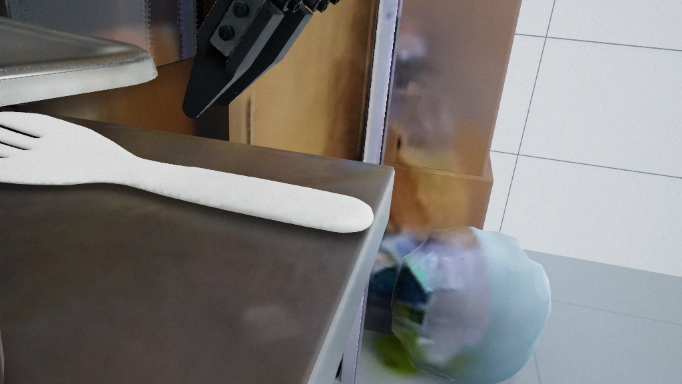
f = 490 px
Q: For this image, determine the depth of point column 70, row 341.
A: 15.2 centimetres
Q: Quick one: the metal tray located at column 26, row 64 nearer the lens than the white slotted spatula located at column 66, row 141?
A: yes
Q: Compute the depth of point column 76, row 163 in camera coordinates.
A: 27.1 centimetres
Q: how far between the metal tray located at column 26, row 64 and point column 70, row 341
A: 11.6 centimetres
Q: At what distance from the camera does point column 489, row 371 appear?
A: 112.7 centimetres
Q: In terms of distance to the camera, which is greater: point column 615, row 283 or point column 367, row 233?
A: point column 615, row 283
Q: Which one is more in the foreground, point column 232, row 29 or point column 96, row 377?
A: point column 96, row 377
